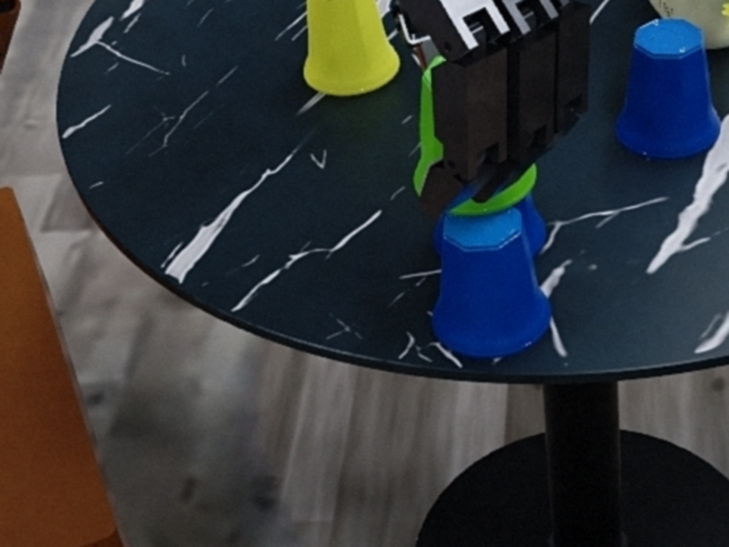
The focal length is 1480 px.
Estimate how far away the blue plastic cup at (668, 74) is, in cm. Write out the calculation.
Actual size ≈ 9.7 cm
Endpoints: (668, 19), (668, 160)
Apparent size = 160 − 19 = 141 px
Distance = focal length × actual size ÷ apparent size = 1480 × 9.7 ÷ 141 = 101.8 cm
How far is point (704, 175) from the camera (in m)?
1.014
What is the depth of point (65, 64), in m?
1.189
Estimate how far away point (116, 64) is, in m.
1.182
